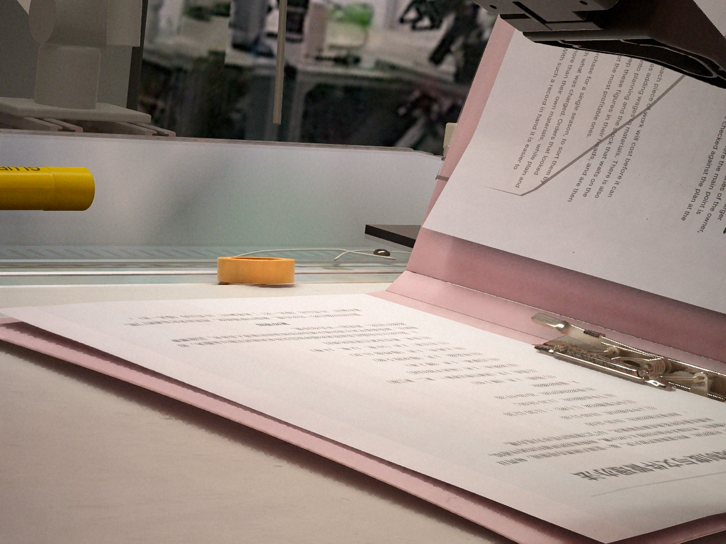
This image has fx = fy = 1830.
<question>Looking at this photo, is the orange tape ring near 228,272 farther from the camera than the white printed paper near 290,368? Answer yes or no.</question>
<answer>yes</answer>
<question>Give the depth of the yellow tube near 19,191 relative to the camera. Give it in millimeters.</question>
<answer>1022</answer>
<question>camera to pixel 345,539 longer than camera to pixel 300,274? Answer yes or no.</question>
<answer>no</answer>
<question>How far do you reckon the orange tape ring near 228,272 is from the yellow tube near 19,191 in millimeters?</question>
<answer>184</answer>
